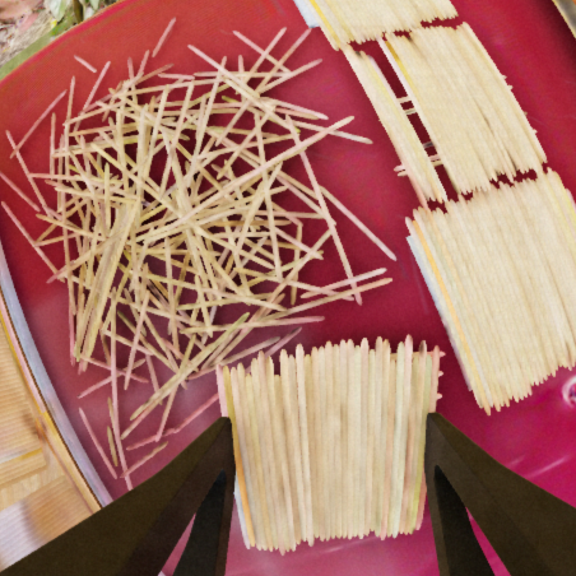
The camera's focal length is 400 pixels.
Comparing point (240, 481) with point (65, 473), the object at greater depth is point (65, 473).
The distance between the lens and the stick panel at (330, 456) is 10.4 cm.
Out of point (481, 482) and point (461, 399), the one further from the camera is point (461, 399).
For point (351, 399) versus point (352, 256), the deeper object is point (352, 256).
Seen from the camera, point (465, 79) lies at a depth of 12.1 cm.
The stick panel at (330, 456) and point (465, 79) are 13.4 cm apart.
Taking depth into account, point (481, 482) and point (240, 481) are 7.0 cm apart.
